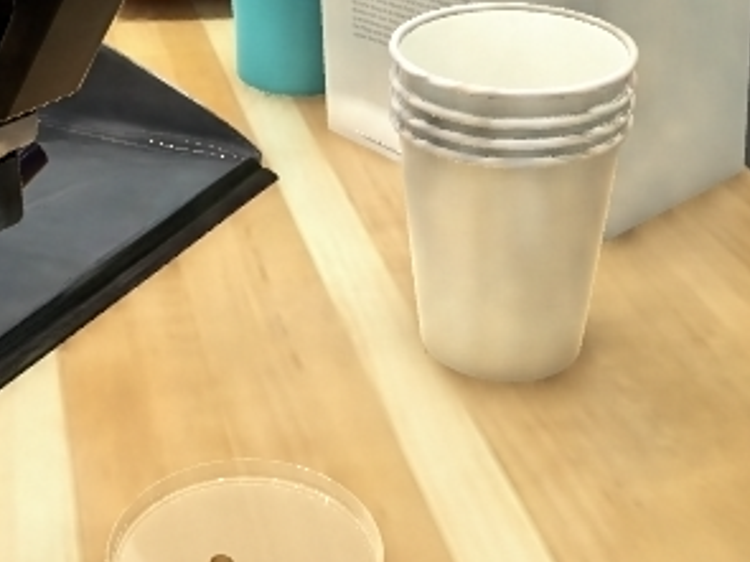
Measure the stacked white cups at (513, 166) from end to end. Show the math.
Physical size ≈ 12.9 cm
Edge pixels: (513, 3), (513, 380)
Size in the image = 380 − 3 = 377 px
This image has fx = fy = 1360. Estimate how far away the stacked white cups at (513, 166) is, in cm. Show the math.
Distance = focal length × physical size ÷ size in the image = 1360 × 12.9 ÷ 377 = 46.5 cm
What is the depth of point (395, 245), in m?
0.55
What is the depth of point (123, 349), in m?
0.49
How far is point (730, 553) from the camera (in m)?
0.38
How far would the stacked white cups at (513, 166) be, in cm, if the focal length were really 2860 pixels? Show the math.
Distance = focal length × physical size ÷ size in the image = 2860 × 12.9 ÷ 377 = 97.9 cm
